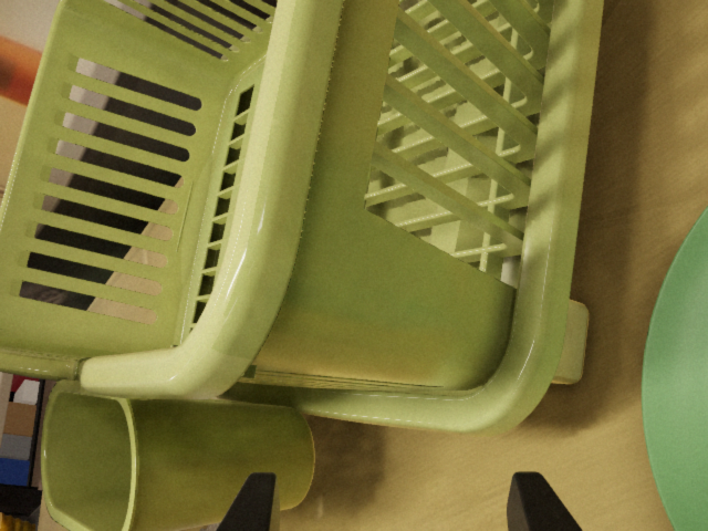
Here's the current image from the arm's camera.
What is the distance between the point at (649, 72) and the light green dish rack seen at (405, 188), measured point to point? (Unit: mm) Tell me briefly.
approx 122 millimeters
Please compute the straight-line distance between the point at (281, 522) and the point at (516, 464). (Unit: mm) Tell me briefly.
Approximately 212 millimeters.
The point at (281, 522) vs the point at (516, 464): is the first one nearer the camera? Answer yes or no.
No.
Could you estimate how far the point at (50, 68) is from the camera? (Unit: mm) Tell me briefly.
It's 584 millimeters away.
